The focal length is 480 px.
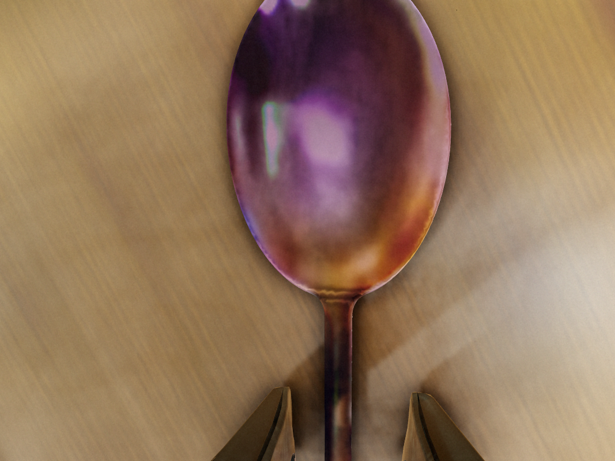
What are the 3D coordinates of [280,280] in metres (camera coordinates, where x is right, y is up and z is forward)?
(-0.005, -0.010, 0.096)

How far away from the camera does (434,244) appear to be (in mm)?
92

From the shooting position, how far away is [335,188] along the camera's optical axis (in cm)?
9.0

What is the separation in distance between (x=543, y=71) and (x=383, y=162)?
0.112 feet

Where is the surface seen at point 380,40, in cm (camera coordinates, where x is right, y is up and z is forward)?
(1.2, 3.1, 7.7)

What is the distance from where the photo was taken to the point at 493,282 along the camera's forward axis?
92mm

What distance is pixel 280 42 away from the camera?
78 millimetres

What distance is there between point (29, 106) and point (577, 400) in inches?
4.86

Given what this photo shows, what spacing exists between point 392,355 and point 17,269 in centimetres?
7.9

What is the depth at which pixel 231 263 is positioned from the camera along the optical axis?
0.096m

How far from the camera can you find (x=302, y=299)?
9.6cm

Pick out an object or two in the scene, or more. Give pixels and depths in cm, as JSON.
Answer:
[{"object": "dark purple spoon", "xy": [310, 73], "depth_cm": 8.1}]

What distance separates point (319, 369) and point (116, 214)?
0.051 meters

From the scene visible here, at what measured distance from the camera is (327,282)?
3.62 inches

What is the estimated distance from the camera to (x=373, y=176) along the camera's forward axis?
89mm
